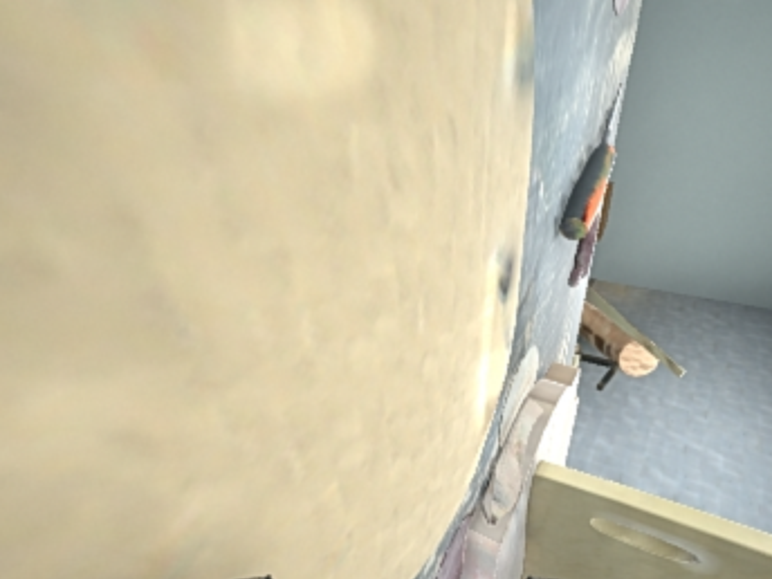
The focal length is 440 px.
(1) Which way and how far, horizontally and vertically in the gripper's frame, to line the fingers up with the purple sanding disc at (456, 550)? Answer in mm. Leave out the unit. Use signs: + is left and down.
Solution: -66, 221
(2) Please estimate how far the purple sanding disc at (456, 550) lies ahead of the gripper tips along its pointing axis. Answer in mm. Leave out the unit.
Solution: 290
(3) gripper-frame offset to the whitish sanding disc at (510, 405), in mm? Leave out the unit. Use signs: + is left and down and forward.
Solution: -129, 90, 355
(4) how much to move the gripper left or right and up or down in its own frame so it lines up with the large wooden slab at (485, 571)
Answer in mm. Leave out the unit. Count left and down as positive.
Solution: -101, 259
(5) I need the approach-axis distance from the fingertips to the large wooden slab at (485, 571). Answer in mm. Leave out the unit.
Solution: 308
